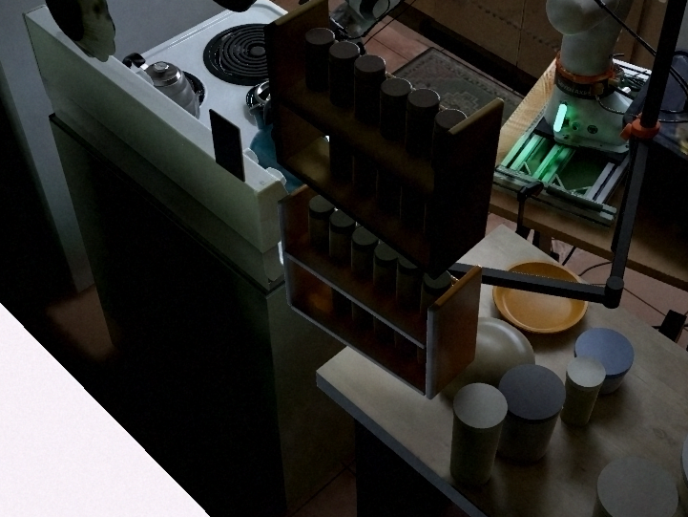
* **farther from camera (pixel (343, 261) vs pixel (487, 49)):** Pixel (487, 49)
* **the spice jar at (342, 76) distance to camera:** 1.34 metres
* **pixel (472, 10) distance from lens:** 3.69 metres
